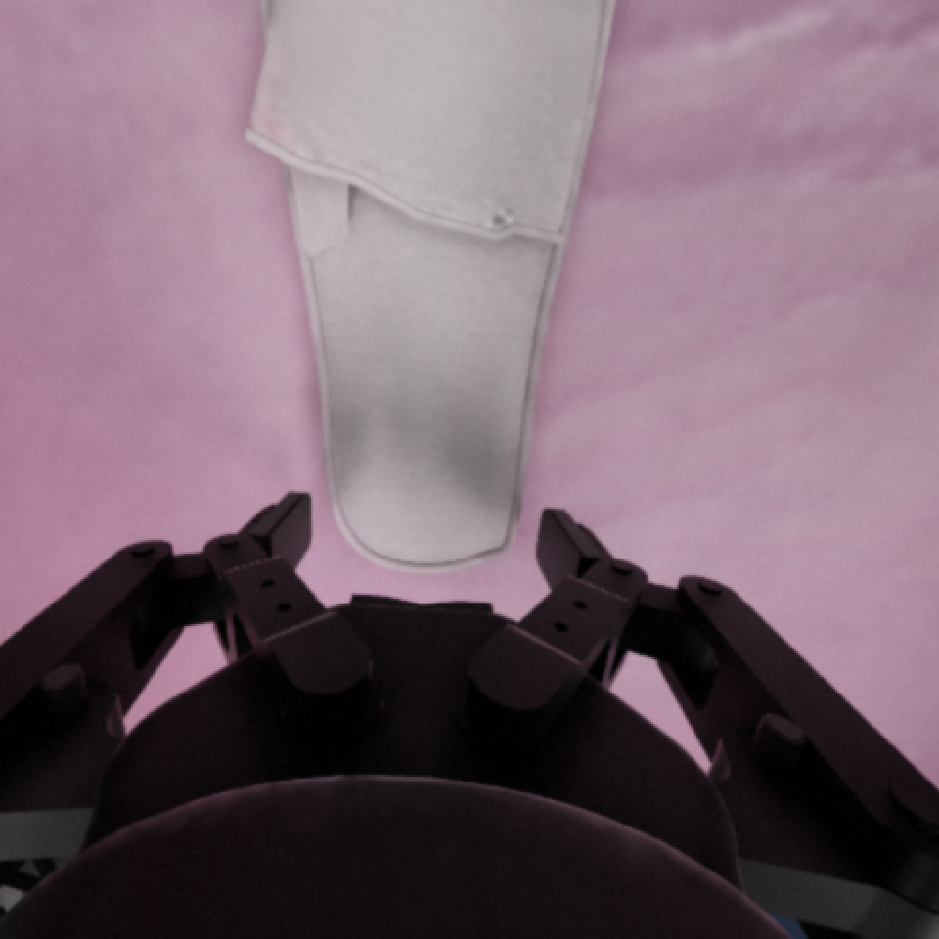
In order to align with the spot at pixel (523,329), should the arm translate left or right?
right
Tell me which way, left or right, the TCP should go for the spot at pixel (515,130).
right
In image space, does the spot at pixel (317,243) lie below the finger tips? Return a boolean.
false
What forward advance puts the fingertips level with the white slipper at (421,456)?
1.2 cm
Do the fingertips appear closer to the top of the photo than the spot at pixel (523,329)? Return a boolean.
false
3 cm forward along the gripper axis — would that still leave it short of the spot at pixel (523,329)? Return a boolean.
false
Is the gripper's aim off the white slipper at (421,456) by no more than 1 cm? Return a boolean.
false
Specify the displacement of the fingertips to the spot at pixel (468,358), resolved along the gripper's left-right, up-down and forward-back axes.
1.6 cm right / 5.9 cm up / 1.5 cm forward
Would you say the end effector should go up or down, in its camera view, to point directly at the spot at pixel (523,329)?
up
